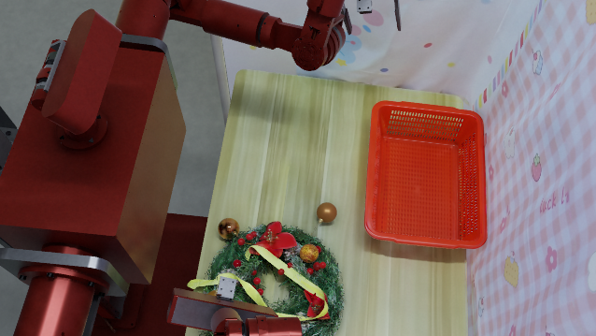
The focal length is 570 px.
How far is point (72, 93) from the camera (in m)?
0.640
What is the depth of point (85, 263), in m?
0.746
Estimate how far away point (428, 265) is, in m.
1.313
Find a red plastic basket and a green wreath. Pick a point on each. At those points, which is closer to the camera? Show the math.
Red plastic basket: at (410, 208), depth ≈ 136.7 cm
Green wreath: at (234, 252), depth ≈ 124.3 cm
Comparison: 124.3 < 136.7
Answer: green wreath
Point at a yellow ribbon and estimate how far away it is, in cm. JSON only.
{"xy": [312, 287], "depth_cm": 118.7}
